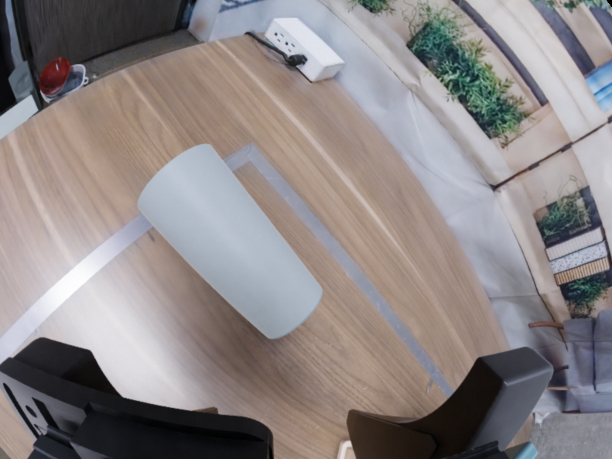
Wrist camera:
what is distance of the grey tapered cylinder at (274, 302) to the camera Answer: roughly 0.220 m
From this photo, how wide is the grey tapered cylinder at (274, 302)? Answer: roughly 0.076 m
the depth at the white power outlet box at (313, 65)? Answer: roughly 0.390 m
